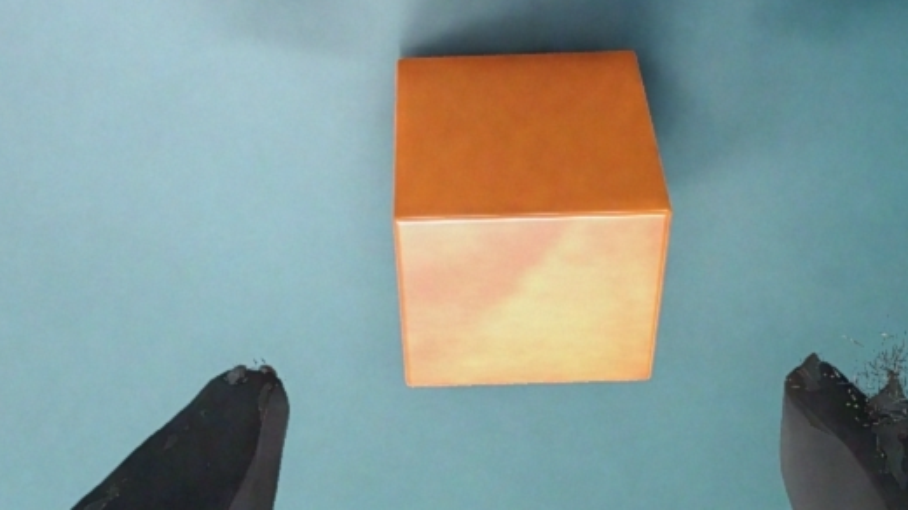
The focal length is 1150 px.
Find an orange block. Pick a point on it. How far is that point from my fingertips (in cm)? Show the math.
Where the fingertips would meet: pixel (528, 381), depth ≈ 10.4 cm
Orange block: pixel (543, 294), depth ≈ 10.9 cm
Ahead = object depth - fingertip depth = 10.9 - 10.4 = 0.5 cm
Right of the fingertips ≈ 0.2 cm
Down from the fingertips ≈ -0.7 cm
Straight-line distance = √(ahead² + right² + down²) = √(0.5² + 0.2² + (-0.7)²) = 0.9 cm
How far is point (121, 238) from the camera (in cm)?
13.9
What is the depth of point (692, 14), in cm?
11.8
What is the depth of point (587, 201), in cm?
10.3
